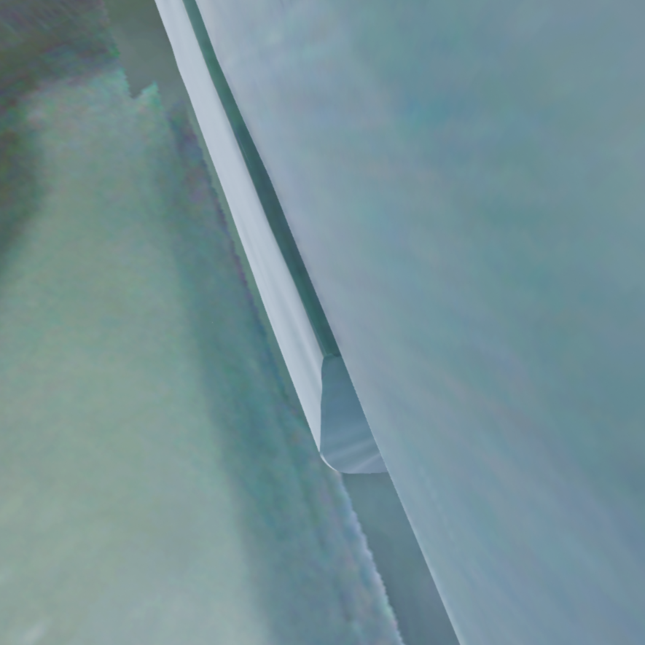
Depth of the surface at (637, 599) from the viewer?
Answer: 8.4 cm
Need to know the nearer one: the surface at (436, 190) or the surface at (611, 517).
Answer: the surface at (611, 517)
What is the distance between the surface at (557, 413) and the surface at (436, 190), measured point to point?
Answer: 4.1 cm
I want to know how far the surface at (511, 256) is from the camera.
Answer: 9.4 cm
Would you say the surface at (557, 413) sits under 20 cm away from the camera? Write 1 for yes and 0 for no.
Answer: 1
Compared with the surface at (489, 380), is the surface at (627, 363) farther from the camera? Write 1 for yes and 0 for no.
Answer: 0
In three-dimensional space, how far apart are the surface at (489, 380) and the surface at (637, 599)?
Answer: 3.7 cm
